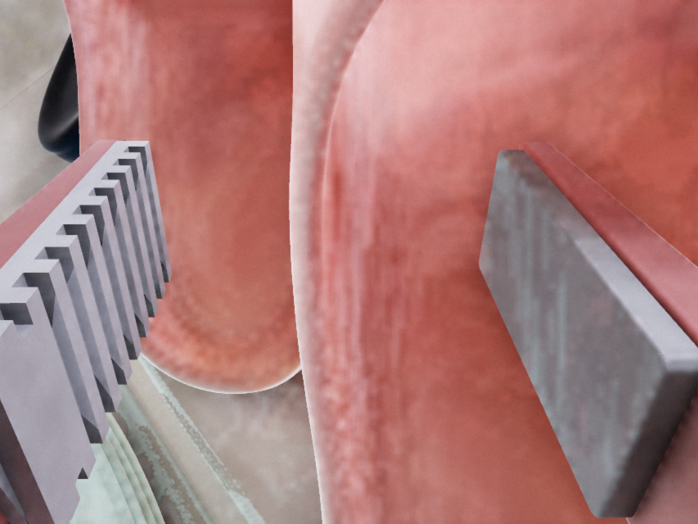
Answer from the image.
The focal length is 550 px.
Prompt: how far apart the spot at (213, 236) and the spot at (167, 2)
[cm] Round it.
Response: Approximately 8 cm.

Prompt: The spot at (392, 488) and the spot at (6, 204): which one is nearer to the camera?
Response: The spot at (392, 488).

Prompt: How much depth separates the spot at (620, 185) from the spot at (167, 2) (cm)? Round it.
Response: Approximately 7 cm.

